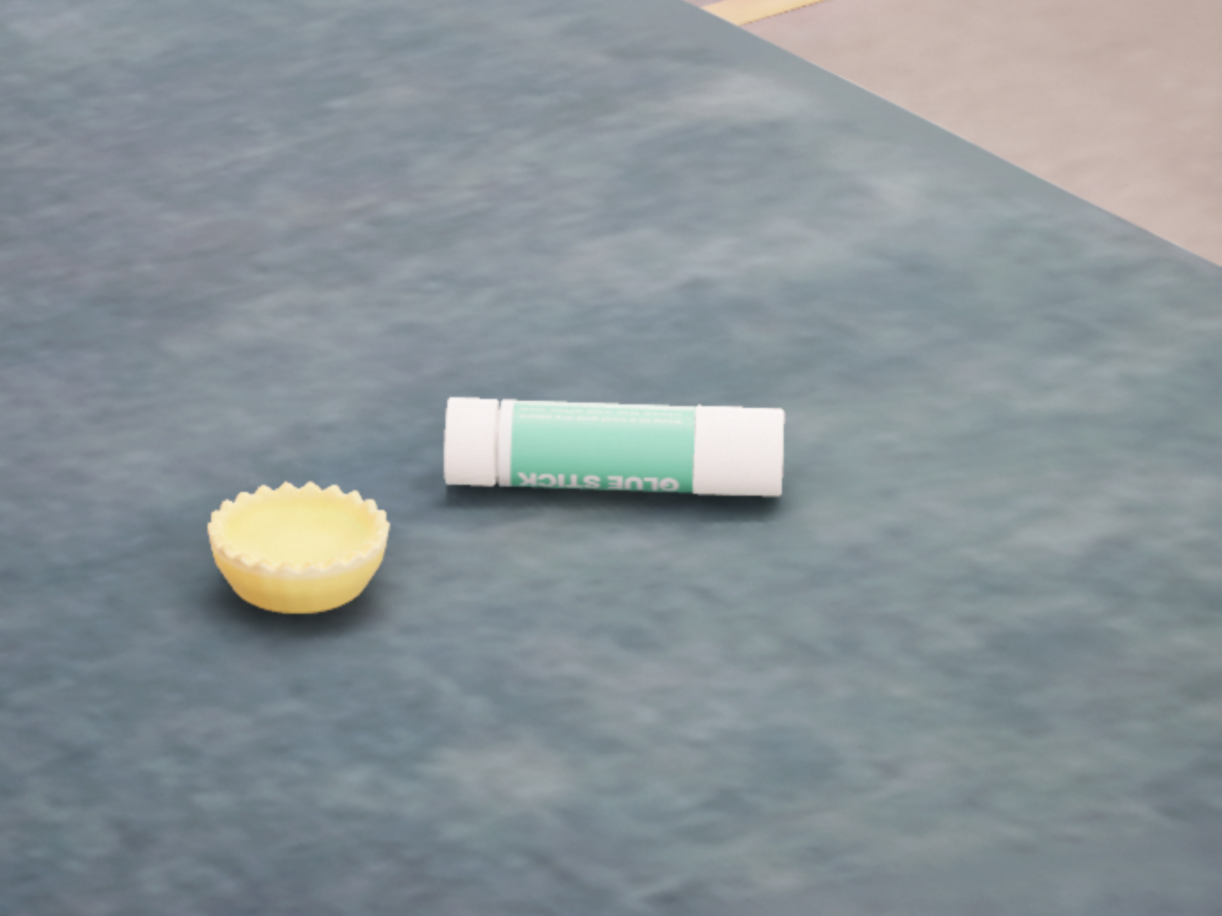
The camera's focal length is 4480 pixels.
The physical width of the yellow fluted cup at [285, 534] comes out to 4.5 centimetres.
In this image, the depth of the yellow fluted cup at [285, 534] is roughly 118.1 centimetres.
